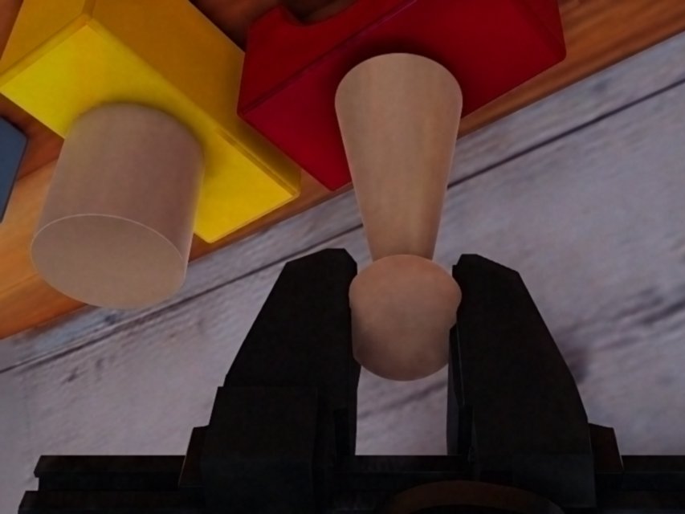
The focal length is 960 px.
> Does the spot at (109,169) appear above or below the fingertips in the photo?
above
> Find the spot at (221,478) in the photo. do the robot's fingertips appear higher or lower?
higher
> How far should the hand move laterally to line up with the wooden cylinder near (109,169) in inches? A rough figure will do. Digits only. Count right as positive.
-2
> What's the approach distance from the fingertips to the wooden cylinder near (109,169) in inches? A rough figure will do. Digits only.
1
